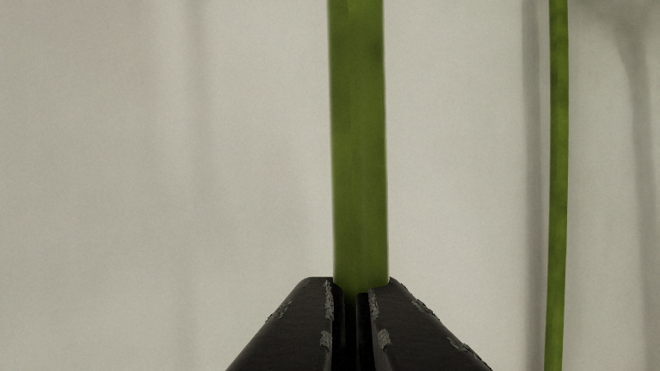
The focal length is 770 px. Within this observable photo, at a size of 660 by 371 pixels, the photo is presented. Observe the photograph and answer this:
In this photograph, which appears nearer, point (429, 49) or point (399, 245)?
point (399, 245)

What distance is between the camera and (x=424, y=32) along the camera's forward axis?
0.737 ft

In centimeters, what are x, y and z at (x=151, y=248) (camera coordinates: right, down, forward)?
(-4.3, 1.5, 18.5)

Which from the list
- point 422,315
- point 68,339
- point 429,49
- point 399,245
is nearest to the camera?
point 422,315

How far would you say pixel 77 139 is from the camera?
0.19m

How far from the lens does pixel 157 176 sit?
7.52 inches

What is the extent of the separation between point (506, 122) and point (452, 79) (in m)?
0.02

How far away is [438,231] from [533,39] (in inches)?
2.82

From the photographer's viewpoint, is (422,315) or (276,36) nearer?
(422,315)

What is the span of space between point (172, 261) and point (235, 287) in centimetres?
1.6

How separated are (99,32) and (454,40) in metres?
0.10

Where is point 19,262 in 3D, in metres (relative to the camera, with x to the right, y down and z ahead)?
(-0.072, 0.018, 0.177)

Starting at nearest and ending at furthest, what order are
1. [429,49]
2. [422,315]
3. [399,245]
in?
[422,315] → [399,245] → [429,49]

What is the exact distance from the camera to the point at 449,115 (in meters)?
0.22

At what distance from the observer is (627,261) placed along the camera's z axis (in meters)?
0.22

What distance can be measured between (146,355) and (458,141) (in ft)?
0.33

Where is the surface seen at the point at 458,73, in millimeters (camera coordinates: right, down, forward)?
(37, -33, 223)

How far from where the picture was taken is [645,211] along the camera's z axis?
0.23 m

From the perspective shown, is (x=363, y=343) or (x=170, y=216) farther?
(x=170, y=216)

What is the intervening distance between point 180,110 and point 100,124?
2.0 cm

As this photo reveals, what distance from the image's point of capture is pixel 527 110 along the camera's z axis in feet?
0.74

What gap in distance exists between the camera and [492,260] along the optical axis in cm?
20.8

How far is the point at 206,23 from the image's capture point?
0.21m
